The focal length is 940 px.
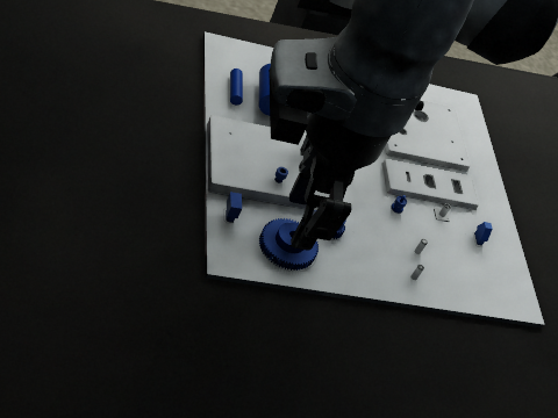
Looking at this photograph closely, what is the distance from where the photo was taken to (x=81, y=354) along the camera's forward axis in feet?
2.704

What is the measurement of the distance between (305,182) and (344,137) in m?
0.141

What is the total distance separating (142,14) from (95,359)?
50.7cm

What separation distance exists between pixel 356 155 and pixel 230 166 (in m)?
0.217

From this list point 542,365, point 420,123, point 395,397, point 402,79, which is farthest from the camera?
point 420,123

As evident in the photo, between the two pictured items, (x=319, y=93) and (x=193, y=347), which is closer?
(x=319, y=93)

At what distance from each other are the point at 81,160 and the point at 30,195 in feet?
0.244

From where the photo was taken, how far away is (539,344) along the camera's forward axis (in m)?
1.010

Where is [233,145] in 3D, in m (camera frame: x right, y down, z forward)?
(-0.050, -0.069, 1.034)

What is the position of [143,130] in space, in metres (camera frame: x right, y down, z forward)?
(-0.148, -0.086, 1.035)

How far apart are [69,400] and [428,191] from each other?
50.0cm

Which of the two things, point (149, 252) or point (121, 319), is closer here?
point (121, 319)

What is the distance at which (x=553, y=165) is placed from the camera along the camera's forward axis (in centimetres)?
123.9

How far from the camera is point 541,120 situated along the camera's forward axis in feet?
4.270

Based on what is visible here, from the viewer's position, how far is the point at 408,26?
0.721 meters

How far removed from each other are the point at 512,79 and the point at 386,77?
0.641m

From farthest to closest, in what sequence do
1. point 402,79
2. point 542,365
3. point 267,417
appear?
point 542,365
point 267,417
point 402,79

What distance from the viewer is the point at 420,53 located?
73.9 centimetres

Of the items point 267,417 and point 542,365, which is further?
point 542,365

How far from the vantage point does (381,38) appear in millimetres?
736

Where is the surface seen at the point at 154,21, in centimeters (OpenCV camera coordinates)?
(-15.3, -23.1, 116.8)

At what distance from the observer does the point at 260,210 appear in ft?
3.282

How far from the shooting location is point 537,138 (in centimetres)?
126.8
